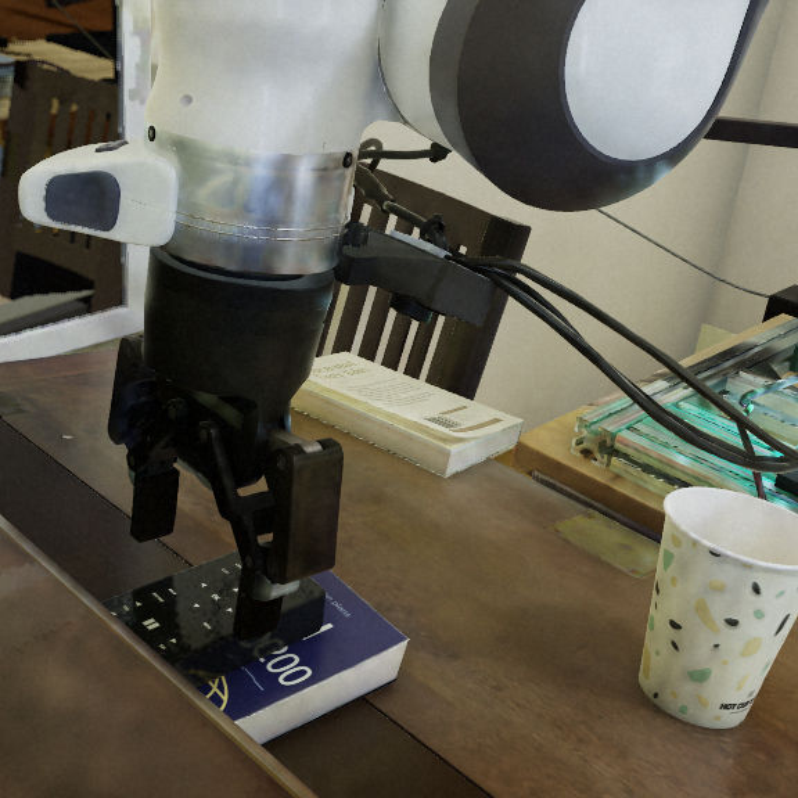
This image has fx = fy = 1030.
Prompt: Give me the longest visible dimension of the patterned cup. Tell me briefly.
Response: 13.1 centimetres or so.

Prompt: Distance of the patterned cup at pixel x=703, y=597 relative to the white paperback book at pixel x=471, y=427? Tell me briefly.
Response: Just about 34.2 centimetres.

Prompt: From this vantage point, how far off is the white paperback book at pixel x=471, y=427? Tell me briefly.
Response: Looks like 85.8 centimetres.

